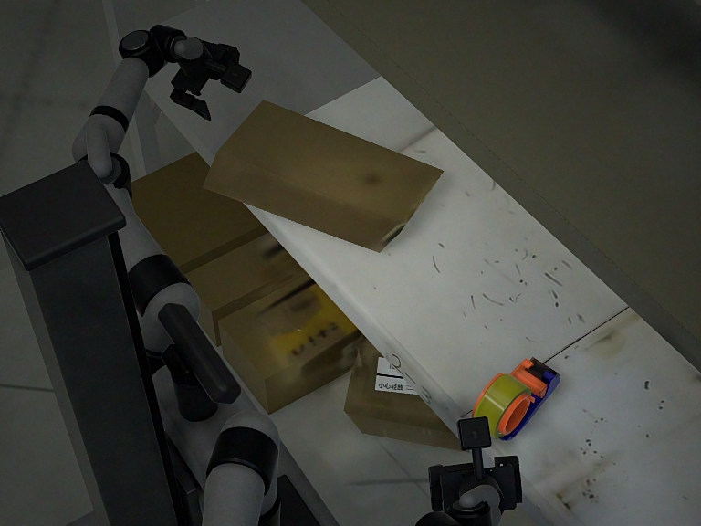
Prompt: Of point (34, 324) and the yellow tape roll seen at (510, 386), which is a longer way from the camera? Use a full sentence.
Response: Of point (34, 324) and the yellow tape roll seen at (510, 386), the one farther from the camera is the yellow tape roll seen at (510, 386).

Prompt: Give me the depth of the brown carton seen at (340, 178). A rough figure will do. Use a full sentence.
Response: The z-distance from the camera to the brown carton seen at (340, 178) is 262cm.

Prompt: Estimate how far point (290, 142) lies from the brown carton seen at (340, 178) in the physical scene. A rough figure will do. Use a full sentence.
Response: A straight line from the brown carton seen at (340, 178) to point (290, 142) would be 13cm long.

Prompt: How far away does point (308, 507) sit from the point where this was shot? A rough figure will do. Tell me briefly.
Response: In camera coordinates, point (308, 507) has a depth of 260cm.

